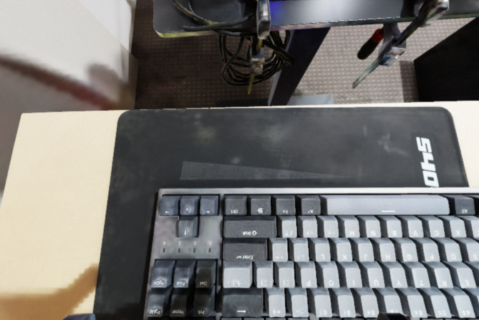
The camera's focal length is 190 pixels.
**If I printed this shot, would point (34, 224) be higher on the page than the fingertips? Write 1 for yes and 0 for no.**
1.

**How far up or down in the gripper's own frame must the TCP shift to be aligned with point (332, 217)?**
1.4 inches down.

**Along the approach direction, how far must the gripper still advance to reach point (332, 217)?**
4.1 inches.

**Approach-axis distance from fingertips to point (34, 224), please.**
5.1 inches.

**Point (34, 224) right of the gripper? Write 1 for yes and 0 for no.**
0

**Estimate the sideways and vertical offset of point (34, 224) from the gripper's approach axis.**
9.0 inches left / 2.3 inches down.

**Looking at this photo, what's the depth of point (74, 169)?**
8.6 inches.

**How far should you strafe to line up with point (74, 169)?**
7.7 inches left.

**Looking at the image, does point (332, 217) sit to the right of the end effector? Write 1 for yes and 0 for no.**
1

